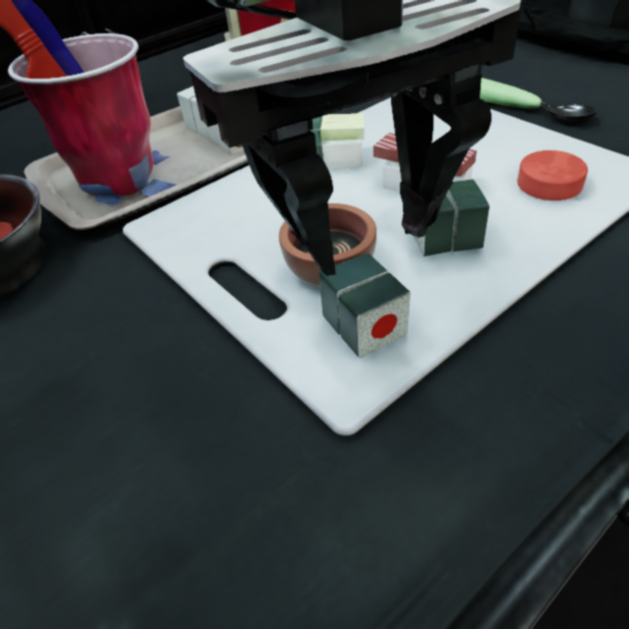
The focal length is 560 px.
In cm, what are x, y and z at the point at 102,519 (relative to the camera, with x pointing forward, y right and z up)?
(28.6, -10.8, -10.4)

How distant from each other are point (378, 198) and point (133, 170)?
0.696 ft

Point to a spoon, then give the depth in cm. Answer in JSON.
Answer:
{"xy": [520, 99], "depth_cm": 55.3}

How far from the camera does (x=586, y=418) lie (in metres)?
0.305

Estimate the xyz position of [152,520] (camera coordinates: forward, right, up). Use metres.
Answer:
(0.284, -0.082, -0.104)

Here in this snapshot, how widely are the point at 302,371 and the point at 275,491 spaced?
76mm

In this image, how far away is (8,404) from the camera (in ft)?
1.135

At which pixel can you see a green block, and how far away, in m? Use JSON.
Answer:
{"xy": [342, 280], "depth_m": 0.334}

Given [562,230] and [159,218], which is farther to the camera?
[159,218]

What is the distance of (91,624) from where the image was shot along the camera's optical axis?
25.1 cm

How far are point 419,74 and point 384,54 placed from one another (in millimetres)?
36

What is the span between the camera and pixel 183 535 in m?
0.277

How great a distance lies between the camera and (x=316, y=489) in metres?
0.288

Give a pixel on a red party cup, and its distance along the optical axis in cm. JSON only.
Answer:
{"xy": [105, 131], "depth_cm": 45.0}

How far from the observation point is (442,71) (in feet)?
0.837

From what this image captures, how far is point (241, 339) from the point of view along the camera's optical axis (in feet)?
1.185

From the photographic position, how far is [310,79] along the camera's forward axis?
0.252m

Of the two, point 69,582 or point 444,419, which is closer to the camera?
point 69,582

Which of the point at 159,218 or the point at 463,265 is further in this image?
the point at 159,218

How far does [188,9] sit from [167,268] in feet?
1.781
